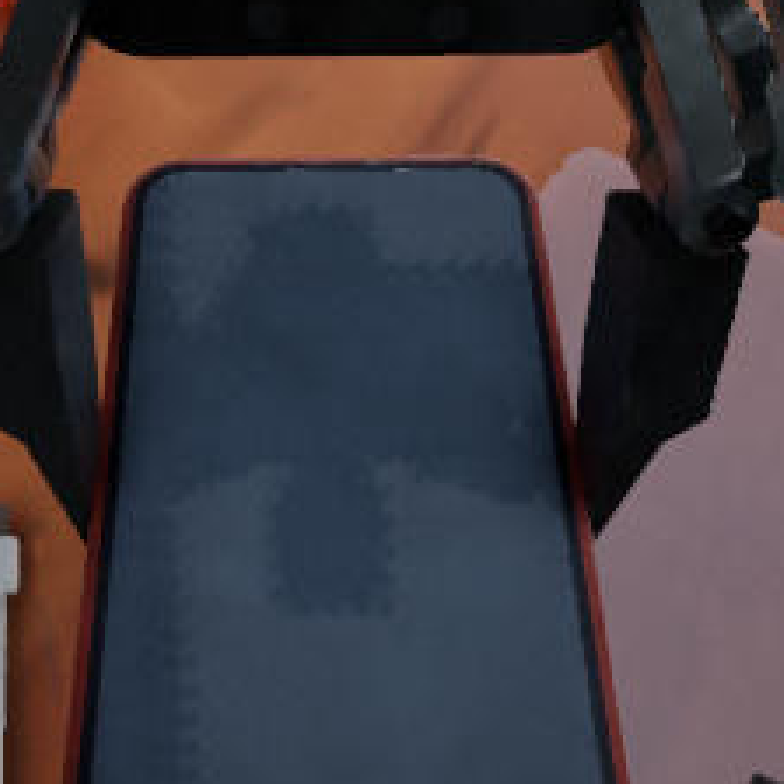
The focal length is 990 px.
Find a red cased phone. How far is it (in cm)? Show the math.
Location: (344, 582)
Opposite edges: (77, 656), (611, 656)
Span in the image = 611 − 77 = 534 px
Actual span ≈ 7.6 cm
Depth = focal length × actual span / span in the image = 990 × 7.6 / 534 = 14.1 cm
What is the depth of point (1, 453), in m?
0.251
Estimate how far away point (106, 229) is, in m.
0.286
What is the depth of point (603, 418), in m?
0.145
